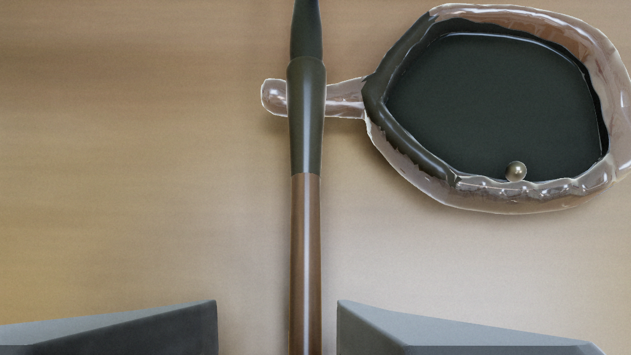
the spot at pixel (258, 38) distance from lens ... 194 millimeters
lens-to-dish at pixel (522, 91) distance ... 167 millimeters
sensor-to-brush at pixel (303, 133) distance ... 146 millimeters
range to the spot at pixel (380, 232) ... 160 millimeters
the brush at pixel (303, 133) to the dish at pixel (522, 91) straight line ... 71 millimeters
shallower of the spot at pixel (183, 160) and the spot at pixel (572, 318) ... the spot at pixel (572, 318)
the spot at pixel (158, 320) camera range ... 81 millimeters
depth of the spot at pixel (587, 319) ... 147 millimeters
